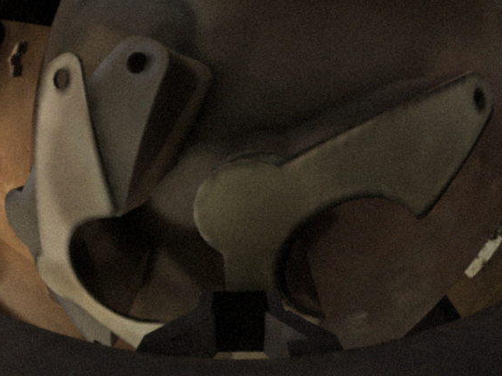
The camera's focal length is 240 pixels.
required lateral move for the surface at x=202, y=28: left
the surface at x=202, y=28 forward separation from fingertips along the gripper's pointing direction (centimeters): 4
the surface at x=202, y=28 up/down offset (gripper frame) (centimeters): 14 up
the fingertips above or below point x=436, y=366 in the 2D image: above
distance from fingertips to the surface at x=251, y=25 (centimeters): 15
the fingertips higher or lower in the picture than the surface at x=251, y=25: lower
